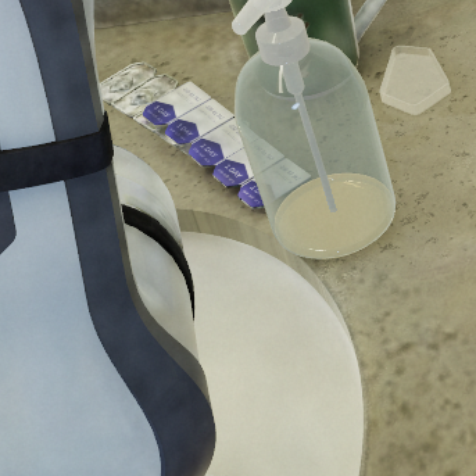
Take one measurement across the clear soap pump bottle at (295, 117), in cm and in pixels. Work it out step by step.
Real size ≈ 7.6 cm
Opposite edges: (240, 136), (367, 93)
Size in the image = √((367 - 240)² + (136 - 93)²) = 134 px
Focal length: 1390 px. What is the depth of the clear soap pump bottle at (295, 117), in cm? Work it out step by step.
Depth = focal length · real size / size in the image = 1390 · 7.6 / 134 = 78.8 cm
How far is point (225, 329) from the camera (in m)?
0.919
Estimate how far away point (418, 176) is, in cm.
88.0
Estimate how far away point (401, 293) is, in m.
0.796
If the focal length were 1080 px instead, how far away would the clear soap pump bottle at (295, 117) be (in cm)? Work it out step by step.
Depth = focal length · real size / size in the image = 1080 · 7.6 / 134 = 61.3 cm
